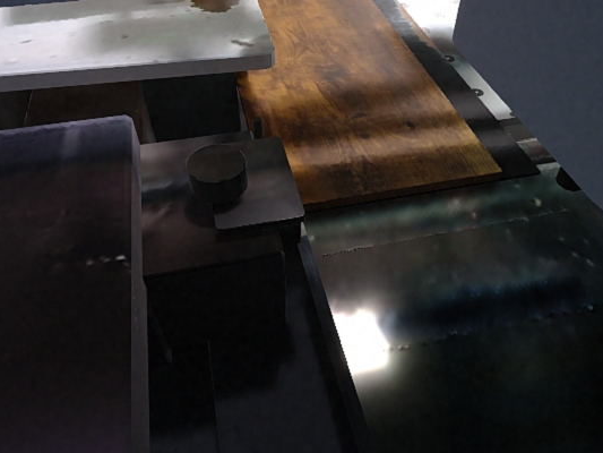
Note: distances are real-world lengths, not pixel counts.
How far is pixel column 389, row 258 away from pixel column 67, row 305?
29.4 cm
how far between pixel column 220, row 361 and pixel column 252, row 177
18.9 cm
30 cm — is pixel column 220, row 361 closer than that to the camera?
nope
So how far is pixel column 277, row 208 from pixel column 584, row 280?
30.8 cm
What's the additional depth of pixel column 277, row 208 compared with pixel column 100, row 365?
14.1 cm
